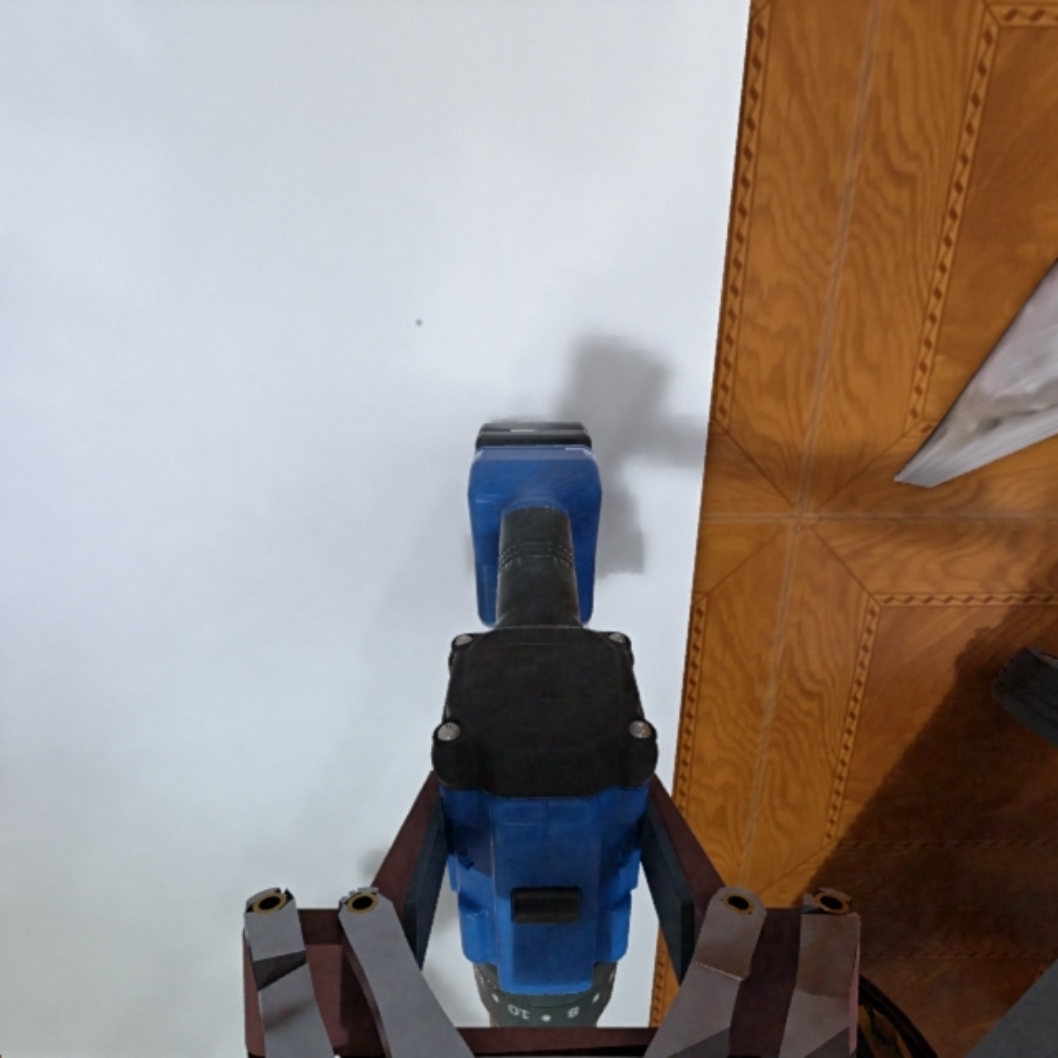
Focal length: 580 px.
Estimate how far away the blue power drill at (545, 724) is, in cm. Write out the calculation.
Physical size ≈ 5.2 cm
Endpoints: (438, 724), (652, 724)
Size in the image = 652 − 438 = 214 px
Depth = focal length × physical size ÷ size in the image = 580 × 5.2 ÷ 214 = 14.1 cm
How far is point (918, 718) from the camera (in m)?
0.52
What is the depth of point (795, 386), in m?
0.43
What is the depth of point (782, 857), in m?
0.56
